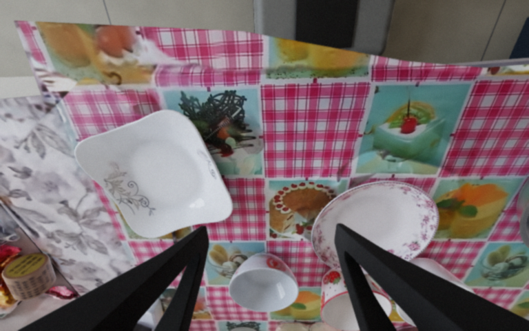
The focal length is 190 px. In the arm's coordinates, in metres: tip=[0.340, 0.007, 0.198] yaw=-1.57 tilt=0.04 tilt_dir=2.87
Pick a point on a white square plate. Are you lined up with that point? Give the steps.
White square plate: pixel (180, 193)
Where the gripper would land: (270, 142)
Gap right in the image ≈ -0.137 m
Gap up in the image ≈ -0.075 m
Image right, in the arm's axes = (cos(yaw), sin(yaw)) = (cos(-1.57), sin(-1.57)) = (0.001, -1.000)
Image up, in the arm's axes = (-sin(yaw), cos(yaw)) = (1.000, 0.001)
Move = gap right × image right + gap up × image up = -0.137 × (0.001, -1.000) + (-0.075) × (1.000, 0.001) = (-0.075, 0.137) m
Goal = tip + move = (0.340, 0.007) + (-0.075, 0.137) = (0.265, 0.144) m
Length of the move = √((-0.075)² + 0.137²) = 0.156 m
Lined up (within 0.02 m)? 0.156 ≥ 0.02, so no
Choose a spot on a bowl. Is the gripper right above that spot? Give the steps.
Bowl: pixel (246, 285)
Where the gripper would land: (270, 142)
Gap right in the image ≈ -0.049 m
Gap up in the image ≈ -0.268 m
Image right, in the arm's axes = (cos(yaw), sin(yaw)) = (cos(-1.57), sin(-1.57)) = (0.001, -1.000)
Image up, in the arm's axes = (-sin(yaw), cos(yaw)) = (1.000, 0.001)
Move = gap right × image right + gap up × image up = -0.049 × (0.001, -1.000) + (-0.268) × (1.000, 0.001) = (-0.268, 0.049) m
Goal = tip + move = (0.340, 0.007) + (-0.268, 0.049) = (0.072, 0.056) m
Length of the move = √((-0.268)² + 0.049²) = 0.272 m
Lined up (within 0.02 m)? 0.272 ≥ 0.02, so no
